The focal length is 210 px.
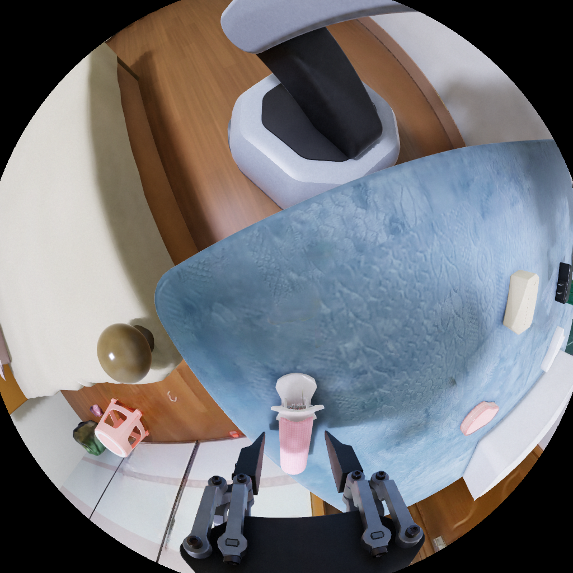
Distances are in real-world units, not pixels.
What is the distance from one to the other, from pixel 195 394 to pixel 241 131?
3.876 ft

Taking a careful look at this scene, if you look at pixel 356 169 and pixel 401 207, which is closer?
pixel 401 207

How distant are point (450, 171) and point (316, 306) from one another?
139 millimetres

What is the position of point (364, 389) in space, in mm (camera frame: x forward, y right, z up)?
(139, 59, -78)

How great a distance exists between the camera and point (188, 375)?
0.93 meters

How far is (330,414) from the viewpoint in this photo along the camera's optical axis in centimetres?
14.4

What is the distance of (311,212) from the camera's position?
111 mm

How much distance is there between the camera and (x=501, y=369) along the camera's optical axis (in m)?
0.14

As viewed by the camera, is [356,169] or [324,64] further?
[356,169]

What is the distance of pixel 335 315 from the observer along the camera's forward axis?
125 millimetres

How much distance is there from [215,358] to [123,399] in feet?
5.16

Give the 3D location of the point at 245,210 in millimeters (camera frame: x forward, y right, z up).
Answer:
(767, -159, 293)

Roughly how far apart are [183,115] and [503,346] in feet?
4.01

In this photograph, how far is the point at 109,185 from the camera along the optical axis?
33.9 centimetres

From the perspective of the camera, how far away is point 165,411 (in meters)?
1.00

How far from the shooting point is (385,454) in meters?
0.16

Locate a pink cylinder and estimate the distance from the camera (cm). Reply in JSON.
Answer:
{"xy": [289, 414], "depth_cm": 10.8}

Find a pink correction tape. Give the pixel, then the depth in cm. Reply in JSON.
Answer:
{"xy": [471, 424], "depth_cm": 14.5}

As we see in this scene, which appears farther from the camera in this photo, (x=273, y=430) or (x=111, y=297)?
(x=111, y=297)
